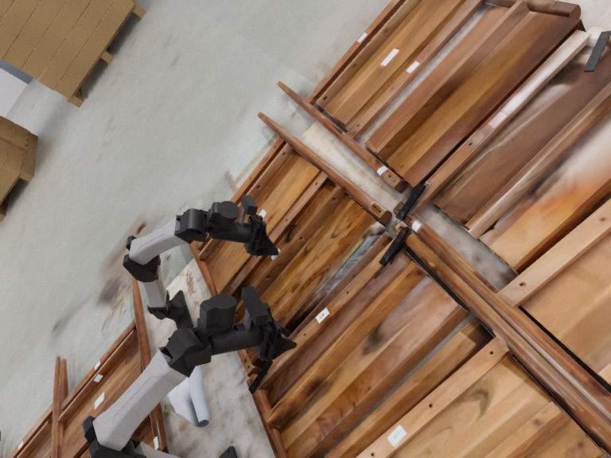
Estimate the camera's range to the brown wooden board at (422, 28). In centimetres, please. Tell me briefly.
129.4cm.
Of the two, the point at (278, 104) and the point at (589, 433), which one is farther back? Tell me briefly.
The more distant is the point at (278, 104).
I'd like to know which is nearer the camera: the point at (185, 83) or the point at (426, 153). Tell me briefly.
Pretty sure it's the point at (426, 153).
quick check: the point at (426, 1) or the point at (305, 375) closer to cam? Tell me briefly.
The point at (305, 375) is closest.
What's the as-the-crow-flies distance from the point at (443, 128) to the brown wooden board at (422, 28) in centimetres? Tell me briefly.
About 42.0cm, straight-line.
